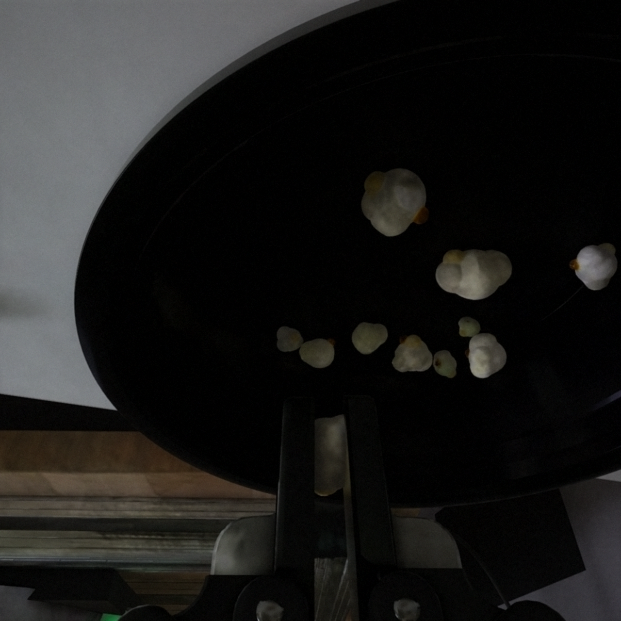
**Question:** Could you estimate how far the surface at [194, 388] is from the camera? Reply in plain English.
**Answer:** 6.4 inches or so.

**Question:** Estimate the distance from the camera to the popcorn at [449, 364]. Reply in plain English.
**Answer:** 7.8 inches from the camera.

**Question:** If I'm looking through this camera, how far away is the surface at [300, 620]? Reply in plain English.
**Answer:** The depth is 3.1 inches.

**Question:** How far away does the surface at [184, 362] sit from the point where this was shot? Reply in plain English.
**Answer:** Approximately 6.2 inches.

**Question:** What is the depth value of the surface at [188, 60]? Reply in plain English.
**Answer:** The camera is 4.9 inches from the surface at [188, 60].

